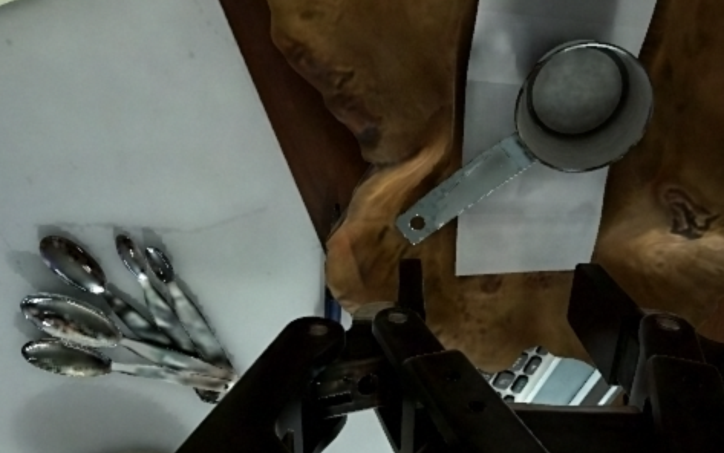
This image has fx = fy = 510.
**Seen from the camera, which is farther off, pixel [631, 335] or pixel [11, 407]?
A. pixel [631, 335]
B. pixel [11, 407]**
B

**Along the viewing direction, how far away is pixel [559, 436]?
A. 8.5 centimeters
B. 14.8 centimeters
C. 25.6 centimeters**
A

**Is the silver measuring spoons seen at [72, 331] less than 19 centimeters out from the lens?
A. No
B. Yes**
A

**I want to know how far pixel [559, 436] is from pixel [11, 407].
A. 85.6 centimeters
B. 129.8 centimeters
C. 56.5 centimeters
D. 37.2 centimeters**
D

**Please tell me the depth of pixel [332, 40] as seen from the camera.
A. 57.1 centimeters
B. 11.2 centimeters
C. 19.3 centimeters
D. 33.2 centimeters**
C

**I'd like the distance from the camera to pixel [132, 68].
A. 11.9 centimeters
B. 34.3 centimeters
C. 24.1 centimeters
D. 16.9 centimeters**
C

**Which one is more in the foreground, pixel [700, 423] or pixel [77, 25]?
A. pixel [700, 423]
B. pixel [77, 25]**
A

